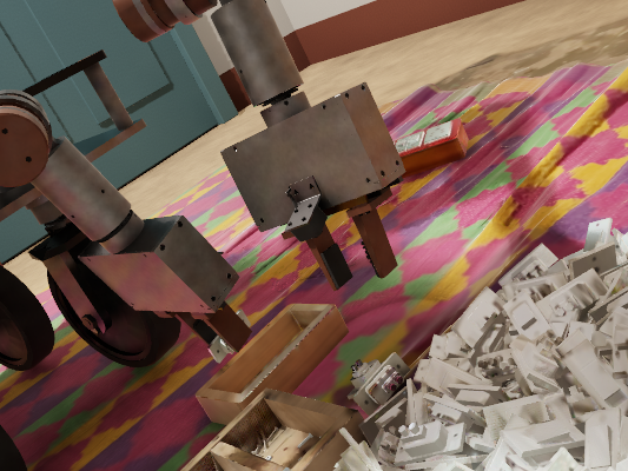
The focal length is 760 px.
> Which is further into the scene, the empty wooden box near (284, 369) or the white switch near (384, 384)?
empty wooden box
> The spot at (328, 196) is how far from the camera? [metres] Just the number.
0.639
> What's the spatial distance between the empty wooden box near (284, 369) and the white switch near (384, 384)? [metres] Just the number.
0.154
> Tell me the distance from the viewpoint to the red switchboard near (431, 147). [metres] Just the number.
1.172
